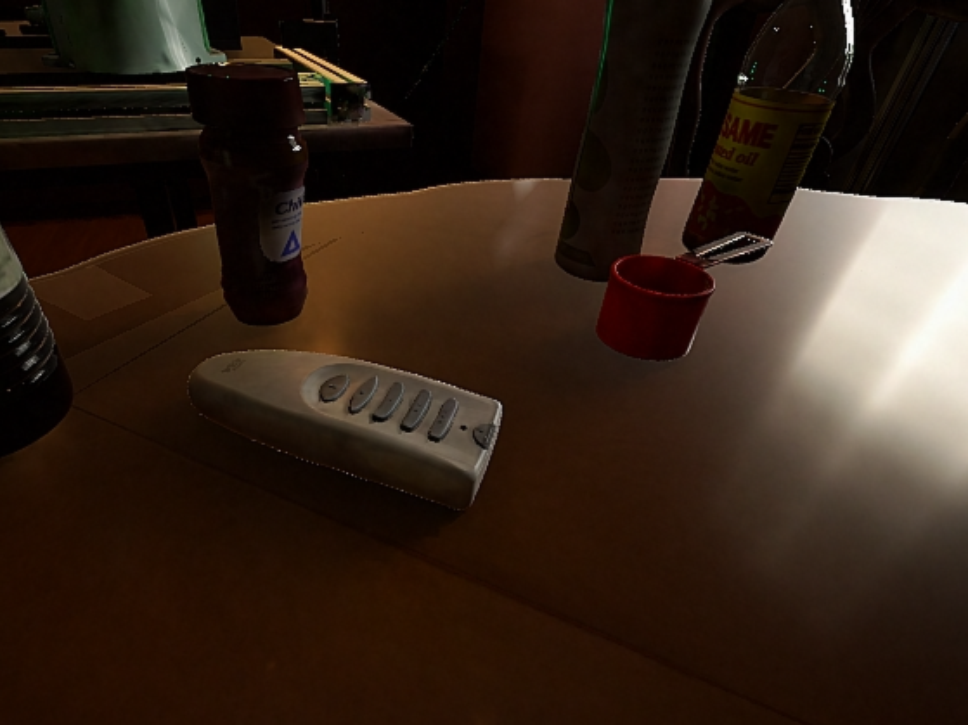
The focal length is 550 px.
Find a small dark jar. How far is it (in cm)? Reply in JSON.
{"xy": [260, 191], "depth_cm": 25.1}
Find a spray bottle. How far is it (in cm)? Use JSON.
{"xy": [639, 118], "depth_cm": 29.6}
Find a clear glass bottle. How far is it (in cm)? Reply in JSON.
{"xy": [766, 123], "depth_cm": 33.1}
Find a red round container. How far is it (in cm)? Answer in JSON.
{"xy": [639, 308], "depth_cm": 27.0}
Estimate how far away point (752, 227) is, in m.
0.365
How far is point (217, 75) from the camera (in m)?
0.228
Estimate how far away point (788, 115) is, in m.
0.325
